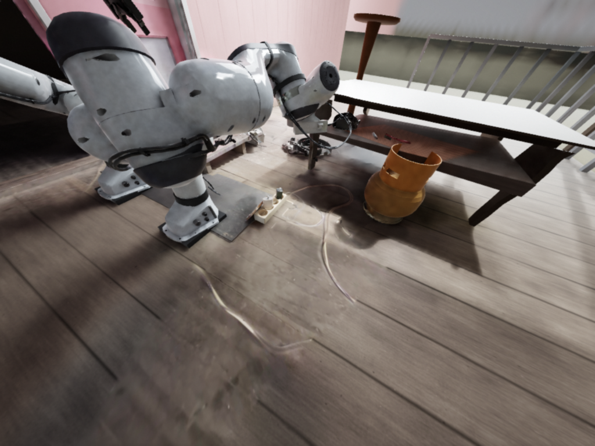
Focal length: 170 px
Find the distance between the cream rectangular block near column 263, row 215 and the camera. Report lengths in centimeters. 79.8
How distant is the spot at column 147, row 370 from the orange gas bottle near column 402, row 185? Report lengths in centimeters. 100.1
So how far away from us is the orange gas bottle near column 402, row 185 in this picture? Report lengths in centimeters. 71.7
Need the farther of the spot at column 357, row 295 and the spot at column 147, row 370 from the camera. spot at column 357, row 295
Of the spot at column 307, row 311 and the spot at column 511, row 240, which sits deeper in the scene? spot at column 511, row 240
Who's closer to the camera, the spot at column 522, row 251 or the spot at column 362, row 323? spot at column 362, row 323
